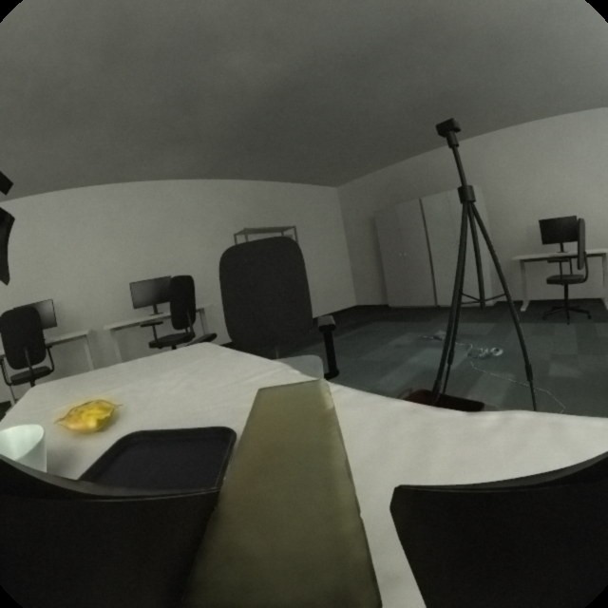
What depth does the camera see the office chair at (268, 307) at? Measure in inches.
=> I'd say 56.6 in.
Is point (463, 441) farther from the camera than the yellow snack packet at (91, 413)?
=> Nope
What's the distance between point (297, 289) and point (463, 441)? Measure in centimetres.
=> That's roughly 125.7 cm.
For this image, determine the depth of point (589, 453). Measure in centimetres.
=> That's 11.7 cm.
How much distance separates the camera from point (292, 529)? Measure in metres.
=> Estimated at 0.049 m.
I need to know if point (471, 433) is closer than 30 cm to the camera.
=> Yep
